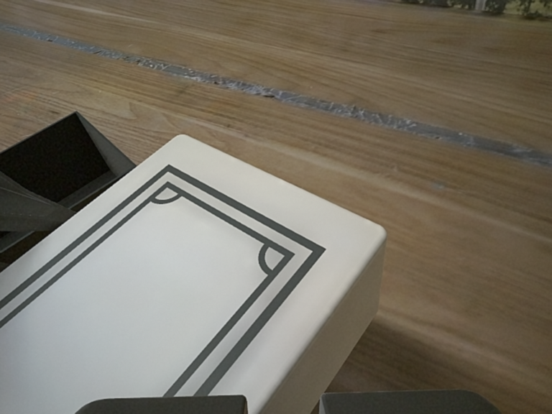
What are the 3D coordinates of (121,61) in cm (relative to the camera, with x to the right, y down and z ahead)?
(-22.2, -20.9, 58.8)

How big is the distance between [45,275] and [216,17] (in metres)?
0.583

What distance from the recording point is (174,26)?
0.639 meters

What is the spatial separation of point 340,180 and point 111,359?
291 mm

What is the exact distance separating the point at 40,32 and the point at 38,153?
1.427 ft

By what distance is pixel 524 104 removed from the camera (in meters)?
0.425

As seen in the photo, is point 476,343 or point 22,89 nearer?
point 476,343

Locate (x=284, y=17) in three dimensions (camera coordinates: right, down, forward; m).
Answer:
(0.013, -0.284, 0.613)

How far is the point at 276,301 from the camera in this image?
135 mm

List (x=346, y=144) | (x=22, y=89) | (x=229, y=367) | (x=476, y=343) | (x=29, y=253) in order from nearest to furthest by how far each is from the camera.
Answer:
1. (x=229, y=367)
2. (x=29, y=253)
3. (x=476, y=343)
4. (x=346, y=144)
5. (x=22, y=89)

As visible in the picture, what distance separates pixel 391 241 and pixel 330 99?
20.5 cm

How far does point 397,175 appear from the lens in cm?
38.4

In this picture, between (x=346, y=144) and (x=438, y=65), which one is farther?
(x=438, y=65)

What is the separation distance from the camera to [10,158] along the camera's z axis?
35.7 cm

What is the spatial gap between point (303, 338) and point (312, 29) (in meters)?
0.540

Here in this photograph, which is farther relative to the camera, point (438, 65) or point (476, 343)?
point (438, 65)

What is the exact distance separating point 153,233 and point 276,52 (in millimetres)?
448

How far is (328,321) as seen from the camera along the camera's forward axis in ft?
0.434

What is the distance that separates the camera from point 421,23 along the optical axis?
1.817ft

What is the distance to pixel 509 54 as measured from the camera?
483mm

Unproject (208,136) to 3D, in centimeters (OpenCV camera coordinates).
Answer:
(-7.6, -7.9, 45.5)

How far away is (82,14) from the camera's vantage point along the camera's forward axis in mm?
711

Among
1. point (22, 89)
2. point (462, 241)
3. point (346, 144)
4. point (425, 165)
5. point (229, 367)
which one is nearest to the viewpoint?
point (229, 367)
